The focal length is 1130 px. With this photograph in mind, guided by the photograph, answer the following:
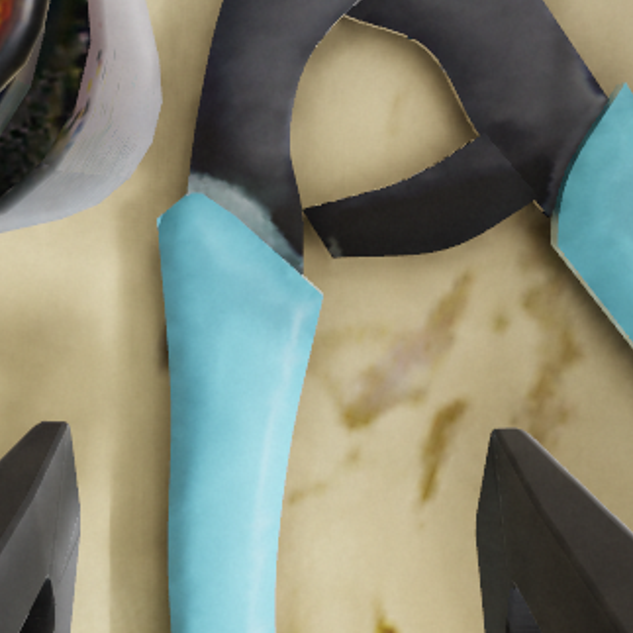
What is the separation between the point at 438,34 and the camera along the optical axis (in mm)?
142

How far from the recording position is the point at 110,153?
4.41 inches

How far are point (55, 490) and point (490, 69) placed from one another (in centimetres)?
7.8

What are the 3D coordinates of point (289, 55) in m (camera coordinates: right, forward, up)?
(-0.003, 0.139, 0.032)

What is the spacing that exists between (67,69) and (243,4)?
5.8 cm

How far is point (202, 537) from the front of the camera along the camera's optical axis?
0.142 metres

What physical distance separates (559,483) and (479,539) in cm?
2.1

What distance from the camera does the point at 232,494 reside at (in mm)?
141

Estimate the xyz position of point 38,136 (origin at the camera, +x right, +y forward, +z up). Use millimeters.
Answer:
(-21, 85, 14)

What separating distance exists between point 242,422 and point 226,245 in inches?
0.87

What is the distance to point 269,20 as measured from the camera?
138 millimetres

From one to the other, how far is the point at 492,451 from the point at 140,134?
5.3 cm

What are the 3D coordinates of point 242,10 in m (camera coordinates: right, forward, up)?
(-0.009, 0.138, 0.038)

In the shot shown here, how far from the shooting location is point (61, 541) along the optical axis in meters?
0.103

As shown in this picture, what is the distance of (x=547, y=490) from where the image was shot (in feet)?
0.306

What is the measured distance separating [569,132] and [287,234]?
3.8 cm

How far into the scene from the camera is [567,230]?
0.144m

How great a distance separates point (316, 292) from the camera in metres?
0.142
